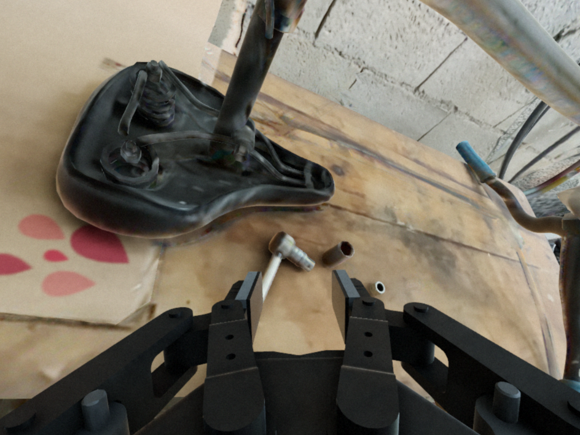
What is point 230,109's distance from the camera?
0.771 feet

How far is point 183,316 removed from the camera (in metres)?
0.10

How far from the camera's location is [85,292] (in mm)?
215

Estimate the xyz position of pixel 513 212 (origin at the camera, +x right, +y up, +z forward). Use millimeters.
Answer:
(444, 10, 542)

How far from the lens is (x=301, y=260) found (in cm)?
30.0

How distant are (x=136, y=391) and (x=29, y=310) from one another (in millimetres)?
180

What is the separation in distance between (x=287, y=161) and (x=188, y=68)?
7.63 inches

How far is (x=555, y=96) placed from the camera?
20.9 centimetres

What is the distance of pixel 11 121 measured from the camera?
24.9cm

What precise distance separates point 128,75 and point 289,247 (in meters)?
0.23

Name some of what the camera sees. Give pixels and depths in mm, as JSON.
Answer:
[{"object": "metal socket", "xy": [332, 261], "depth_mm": 321}, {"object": "upside-down bicycle", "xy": [153, 136], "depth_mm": 219}, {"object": "silver ratchet wrench", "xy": [287, 250], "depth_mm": 291}]

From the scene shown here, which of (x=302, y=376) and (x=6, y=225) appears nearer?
(x=302, y=376)

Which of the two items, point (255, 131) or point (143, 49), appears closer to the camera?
point (255, 131)

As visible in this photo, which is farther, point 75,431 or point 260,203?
point 260,203

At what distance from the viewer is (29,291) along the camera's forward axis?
20.1 centimetres

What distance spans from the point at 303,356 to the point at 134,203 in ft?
0.56

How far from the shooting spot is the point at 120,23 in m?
0.35

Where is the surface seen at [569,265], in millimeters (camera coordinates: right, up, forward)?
(422, -72, 411)
